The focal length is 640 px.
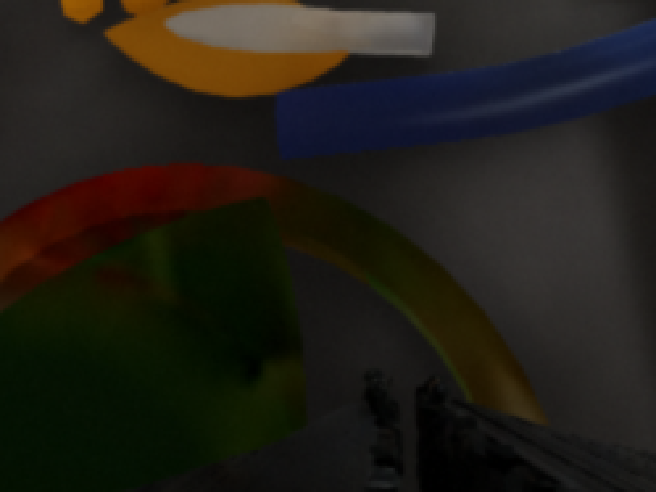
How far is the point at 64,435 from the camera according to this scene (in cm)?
8.0

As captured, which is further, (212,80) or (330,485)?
(212,80)

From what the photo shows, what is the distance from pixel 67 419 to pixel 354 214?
0.044m

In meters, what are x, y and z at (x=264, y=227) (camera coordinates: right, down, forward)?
(-0.008, -0.002, 0.085)

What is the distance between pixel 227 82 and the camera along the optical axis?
4.00 inches

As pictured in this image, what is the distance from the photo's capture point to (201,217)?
87mm

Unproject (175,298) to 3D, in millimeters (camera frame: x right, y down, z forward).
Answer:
(-19, 7, 83)

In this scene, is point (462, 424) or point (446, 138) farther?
point (446, 138)

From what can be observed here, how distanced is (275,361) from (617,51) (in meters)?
0.067

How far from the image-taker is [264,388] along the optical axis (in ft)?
0.259

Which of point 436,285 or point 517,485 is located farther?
point 436,285

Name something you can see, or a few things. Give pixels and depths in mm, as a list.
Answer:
- blue curved tube [586,64]: 92 mm
- tape roll [151,203]: 90 mm
- loose petal [204,48]: 104 mm

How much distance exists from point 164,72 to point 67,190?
26mm

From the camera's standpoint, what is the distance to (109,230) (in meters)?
0.093

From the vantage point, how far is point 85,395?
81 millimetres

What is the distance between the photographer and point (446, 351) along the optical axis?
0.078 meters

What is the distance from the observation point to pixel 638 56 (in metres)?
0.092
